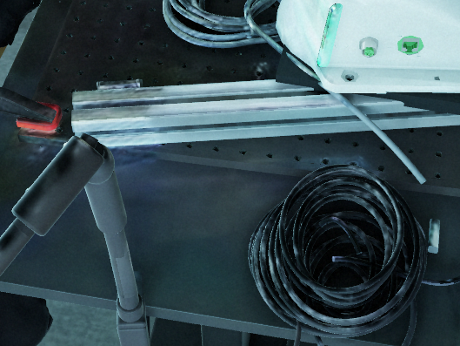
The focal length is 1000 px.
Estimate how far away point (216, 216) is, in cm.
89.0
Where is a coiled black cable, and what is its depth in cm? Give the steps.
Position in the image: (390, 309)
Opposite edges: (248, 254), (426, 254)
Apparent span = 426 - 248 = 178 px
True span ≈ 14.7 cm
Depth = focal length × true span / apparent span = 1000 × 14.7 / 178 = 82.6 cm
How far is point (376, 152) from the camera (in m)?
0.921
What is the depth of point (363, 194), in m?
0.867
